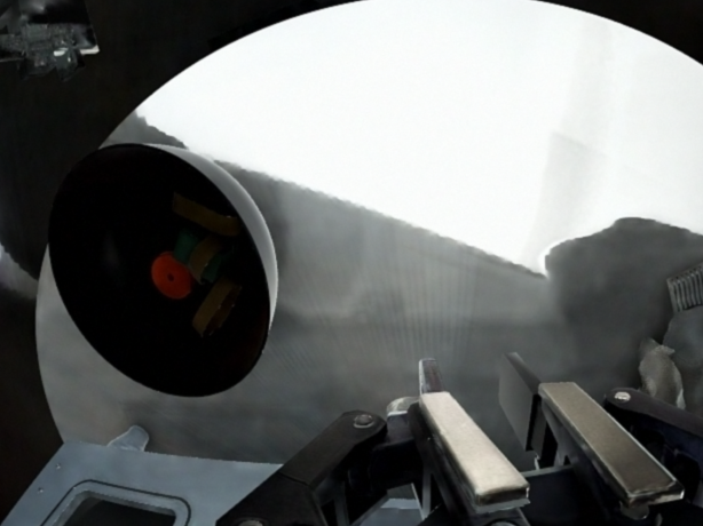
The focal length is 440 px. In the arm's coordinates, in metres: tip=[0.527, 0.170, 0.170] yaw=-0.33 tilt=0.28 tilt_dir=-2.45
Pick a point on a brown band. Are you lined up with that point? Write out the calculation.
Brown band: pixel (218, 242)
Spot straight below the gripper: (460, 259)
Offset right in the picture ≈ -0.147 m
Offset up in the picture ≈ 0.024 m
Picture right, in the arm's axes = (cos(yaw), sin(yaw)) = (cos(-0.33), sin(-0.33)) = (0.946, -0.324)
Picture up, in the arm's axes = (-sin(yaw), cos(yaw)) = (0.324, 0.946)
Move = offset right × picture right + offset up × picture up = -0.147 × (0.946, -0.324) + 0.024 × (0.324, 0.946) = (-0.131, 0.070) m
Goal = tip + move = (0.527, 0.170) + (-0.131, 0.070) = (0.396, 0.240) m
Distance to move = √((-0.131)² + 0.070²) = 0.149 m
Lined up (within 0.02 m)? 0.149 ≥ 0.02, so no
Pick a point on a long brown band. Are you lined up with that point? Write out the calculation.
Long brown band: pixel (202, 214)
Spot straight below the gripper: (460, 259)
Offset right in the picture ≈ -0.160 m
Offset up in the picture ≈ 0.040 m
Picture right, in the arm's axes = (cos(yaw), sin(yaw)) = (cos(-0.33), sin(-0.33)) = (0.946, -0.324)
Picture up, in the arm's axes = (-sin(yaw), cos(yaw)) = (0.324, 0.946)
Move = offset right × picture right + offset up × picture up = -0.160 × (0.946, -0.324) + 0.040 × (0.324, 0.946) = (-0.138, 0.090) m
Goal = tip + move = (0.527, 0.170) + (-0.138, 0.090) = (0.389, 0.260) m
Distance to move = √((-0.138)² + 0.090²) = 0.165 m
Lined up (within 0.02 m)? 0.165 ≥ 0.02, so no
